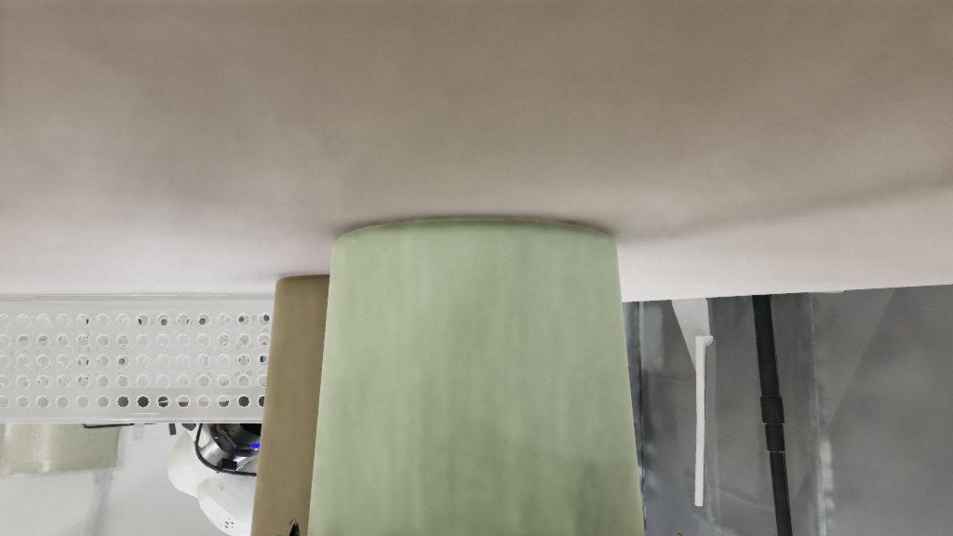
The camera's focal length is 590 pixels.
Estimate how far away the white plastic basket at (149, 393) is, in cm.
35.2
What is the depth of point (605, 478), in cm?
10.9
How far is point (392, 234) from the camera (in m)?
0.112
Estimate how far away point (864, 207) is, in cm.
10.2
